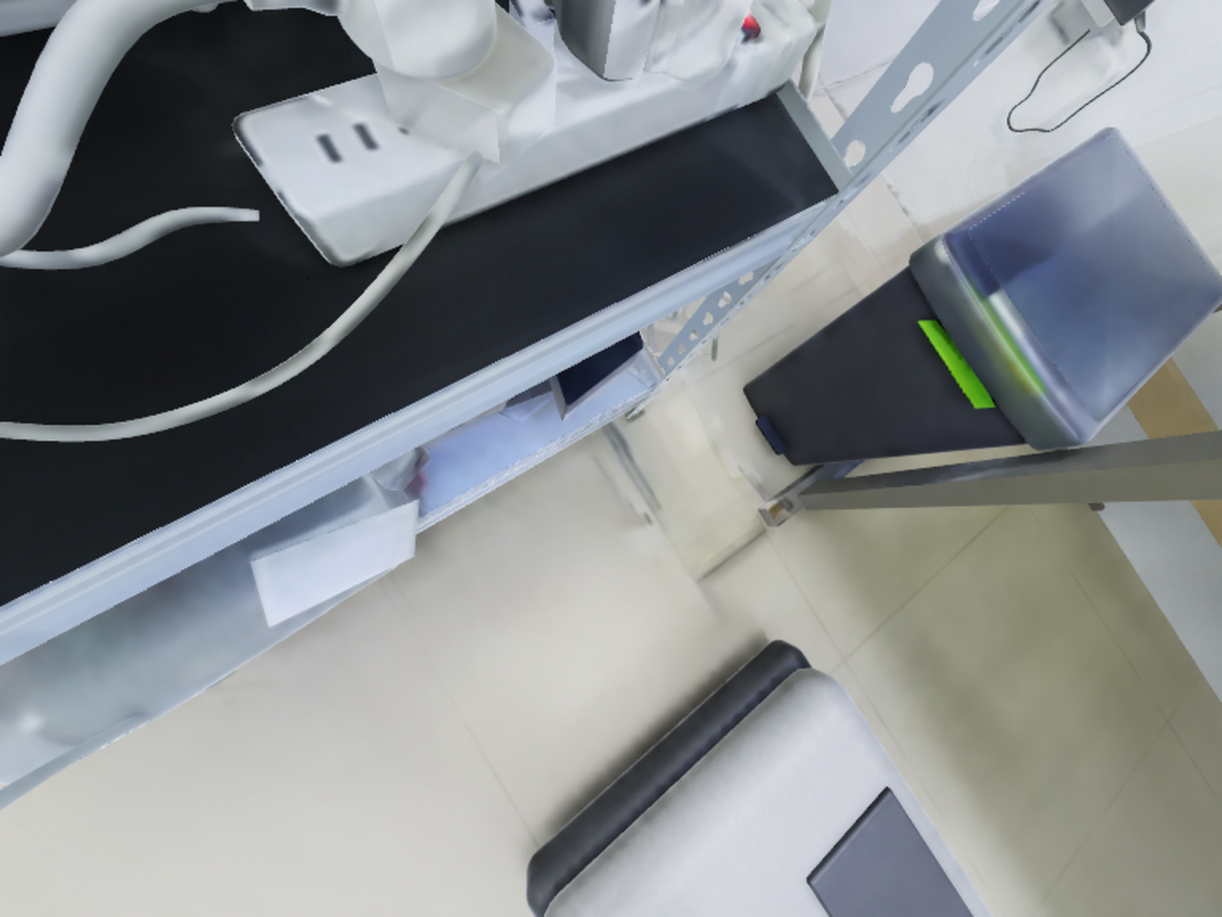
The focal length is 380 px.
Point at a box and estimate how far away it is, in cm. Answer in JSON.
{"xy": [1105, 279], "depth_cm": 38.4}
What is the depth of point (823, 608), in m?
0.723
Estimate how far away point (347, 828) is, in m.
0.531
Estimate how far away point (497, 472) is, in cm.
48.4
